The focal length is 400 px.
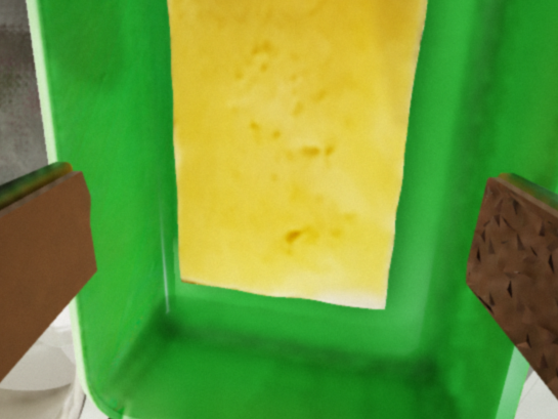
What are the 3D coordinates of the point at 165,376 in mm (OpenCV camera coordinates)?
(-48, 71, 170)

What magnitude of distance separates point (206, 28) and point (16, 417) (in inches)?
16.37

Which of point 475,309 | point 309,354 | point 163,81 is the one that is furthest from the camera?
point 309,354

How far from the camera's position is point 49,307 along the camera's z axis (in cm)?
7.3

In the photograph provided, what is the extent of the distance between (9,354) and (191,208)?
0.09 meters

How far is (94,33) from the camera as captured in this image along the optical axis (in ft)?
0.43

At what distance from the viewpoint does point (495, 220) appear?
0.261 ft

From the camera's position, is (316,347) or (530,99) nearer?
(530,99)

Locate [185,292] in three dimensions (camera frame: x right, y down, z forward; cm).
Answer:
(-4.4, 3.9, 18.6)

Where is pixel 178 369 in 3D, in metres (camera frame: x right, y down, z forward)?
(-0.044, 0.069, 0.173)

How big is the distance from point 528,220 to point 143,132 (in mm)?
137

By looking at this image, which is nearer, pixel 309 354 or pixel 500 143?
pixel 500 143

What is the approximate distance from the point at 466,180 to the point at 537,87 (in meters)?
0.04

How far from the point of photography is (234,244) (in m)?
0.15

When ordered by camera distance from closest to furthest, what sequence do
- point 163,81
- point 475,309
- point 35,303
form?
1. point 35,303
2. point 475,309
3. point 163,81

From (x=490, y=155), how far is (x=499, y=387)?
0.07 meters

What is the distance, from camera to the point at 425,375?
0.557ft

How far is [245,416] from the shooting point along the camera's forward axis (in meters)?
0.15

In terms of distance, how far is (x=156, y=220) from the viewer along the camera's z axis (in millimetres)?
175

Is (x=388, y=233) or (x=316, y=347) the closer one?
(x=388, y=233)

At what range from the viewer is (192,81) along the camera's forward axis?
0.446ft

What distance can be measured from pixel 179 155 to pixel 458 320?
0.12 meters

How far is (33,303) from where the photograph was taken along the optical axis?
6.8 centimetres
